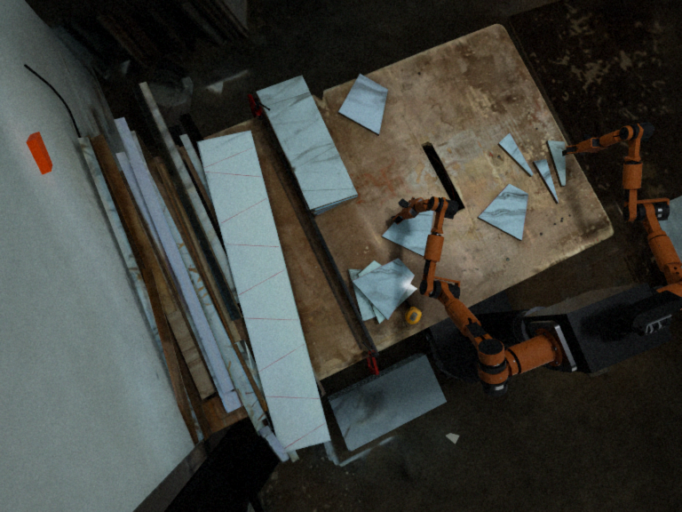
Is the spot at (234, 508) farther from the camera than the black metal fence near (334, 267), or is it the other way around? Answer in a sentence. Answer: Seen from the camera, of the spot at (234, 508) and the black metal fence near (334, 267) the further one is the spot at (234, 508).
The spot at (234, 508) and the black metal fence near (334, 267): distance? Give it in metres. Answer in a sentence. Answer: The segment joining the spot at (234, 508) and the black metal fence near (334, 267) has a length of 1.57 metres.
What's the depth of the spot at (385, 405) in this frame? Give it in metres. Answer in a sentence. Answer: The camera is separated from the spot at (385, 405) by 2.48 metres.
